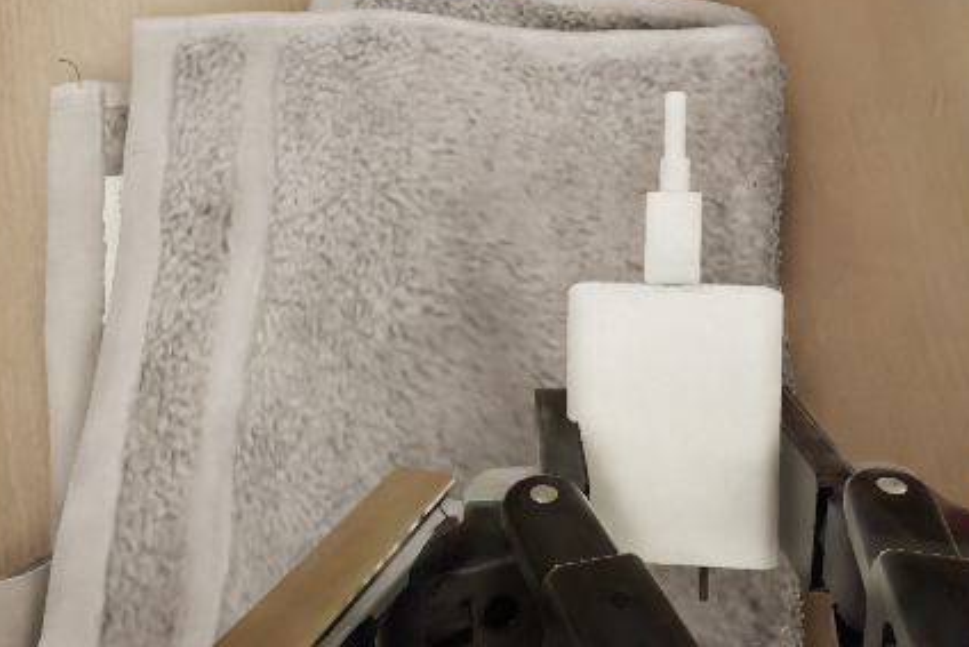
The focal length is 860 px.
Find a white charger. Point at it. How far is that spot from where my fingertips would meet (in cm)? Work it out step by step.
Where the fingertips would meet: pixel (656, 427), depth ≈ 17.1 cm
White charger: pixel (695, 389), depth ≈ 14.7 cm
Ahead = object depth - fingertip depth = 14.7 - 17.1 = -2.4 cm
Right of the fingertips ≈ 0.3 cm
Down from the fingertips ≈ -1.2 cm
Distance = √(ahead² + right² + down²) = √((-2.4)² + 0.3² + (-1.2)²) = 2.7 cm
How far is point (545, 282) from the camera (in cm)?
21.0
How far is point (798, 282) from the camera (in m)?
0.227
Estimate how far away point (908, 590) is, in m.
0.095
